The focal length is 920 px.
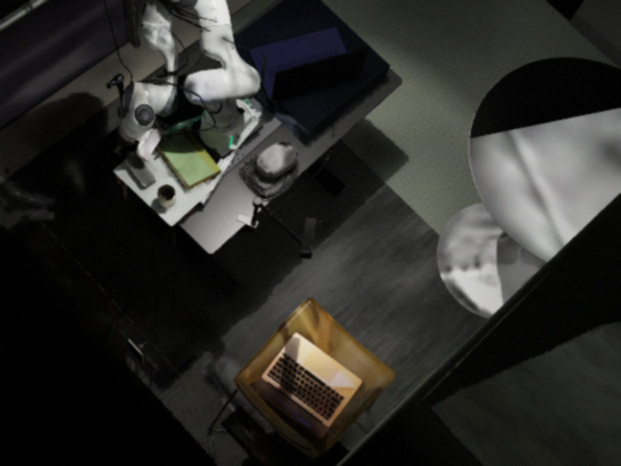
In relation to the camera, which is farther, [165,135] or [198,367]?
[198,367]

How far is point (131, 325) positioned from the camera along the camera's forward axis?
4.07 m

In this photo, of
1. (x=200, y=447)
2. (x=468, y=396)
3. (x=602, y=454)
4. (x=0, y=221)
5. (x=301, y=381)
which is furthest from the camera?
(x=0, y=221)

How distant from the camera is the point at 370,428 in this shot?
403.0 centimetres

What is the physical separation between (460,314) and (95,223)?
5.728ft

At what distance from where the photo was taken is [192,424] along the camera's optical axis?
12.929ft

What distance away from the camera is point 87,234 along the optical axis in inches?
165.49

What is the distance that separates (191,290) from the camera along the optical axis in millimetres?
4165

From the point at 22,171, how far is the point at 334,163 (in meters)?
1.48

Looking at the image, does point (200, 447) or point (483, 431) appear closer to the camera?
point (483, 431)

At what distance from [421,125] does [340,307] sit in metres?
1.07

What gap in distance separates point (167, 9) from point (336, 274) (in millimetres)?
1760

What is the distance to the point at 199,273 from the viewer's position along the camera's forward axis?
165.38 inches

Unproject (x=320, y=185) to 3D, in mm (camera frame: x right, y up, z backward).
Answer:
(50, 232, -4449)

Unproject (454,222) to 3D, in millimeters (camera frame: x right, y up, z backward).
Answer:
(698, 50, -4451)

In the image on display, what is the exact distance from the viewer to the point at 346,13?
190.80 inches

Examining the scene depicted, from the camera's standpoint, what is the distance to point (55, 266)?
412.8 centimetres
